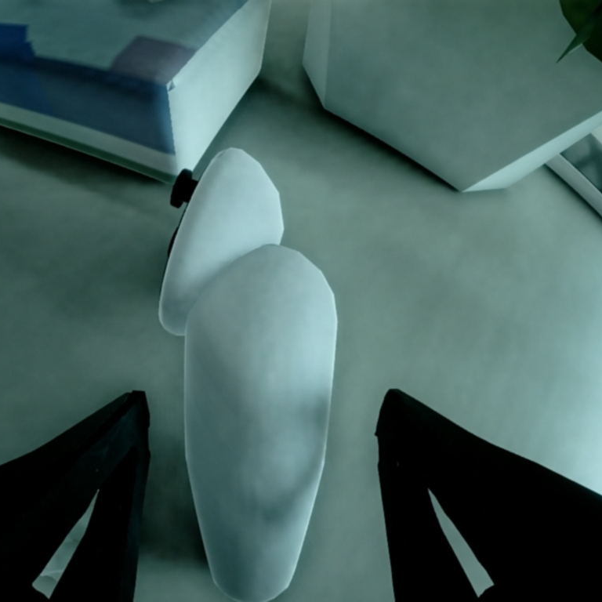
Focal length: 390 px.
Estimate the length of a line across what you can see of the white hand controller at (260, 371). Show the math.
Actual span ≈ 3.7 cm
Edges: (184, 386), (334, 358)
Apparent span = √((334 − 184)² + (386 − 358)²) = 153 px
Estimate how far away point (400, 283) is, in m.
0.15
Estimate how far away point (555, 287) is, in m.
0.16
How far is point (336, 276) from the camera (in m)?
0.15
